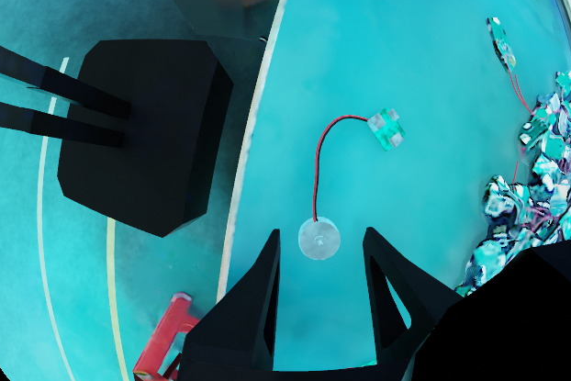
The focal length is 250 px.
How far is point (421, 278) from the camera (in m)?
0.07
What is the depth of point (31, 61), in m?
0.26
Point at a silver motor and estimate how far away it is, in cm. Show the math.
Pixel: (320, 233)
Endpoints: (319, 216), (319, 259)
Size in pixels = 259 - 216 = 43 px
True size ≈ 2.5 cm
Depth = focal length × true size / size in pixels = 250 × 2.5 / 43 = 14.5 cm
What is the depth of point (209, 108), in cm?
69.4
